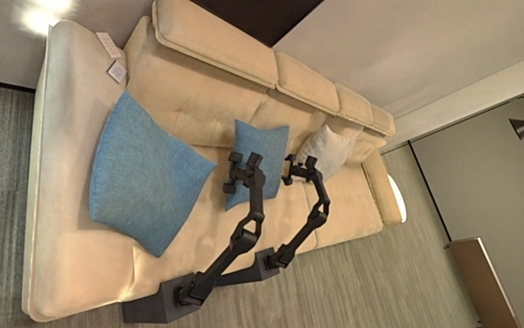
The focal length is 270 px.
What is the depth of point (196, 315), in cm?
145.4
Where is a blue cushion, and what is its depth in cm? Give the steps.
Location: (169, 172)
Endpoints: (97, 149), (194, 204)
Size in the image = sqrt((194 - 97)^2 + (204 - 149)^2) = 112 px
Real size: about 35.7 cm
Depth = focal length * real size / size in the image = 270 * 35.7 / 112 = 86.1 cm
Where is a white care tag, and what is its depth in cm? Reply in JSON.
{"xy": [118, 71], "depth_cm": 99.9}
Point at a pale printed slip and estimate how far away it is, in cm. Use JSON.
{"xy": [105, 39], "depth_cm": 99.2}
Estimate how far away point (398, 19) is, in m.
1.404
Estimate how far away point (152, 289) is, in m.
0.974
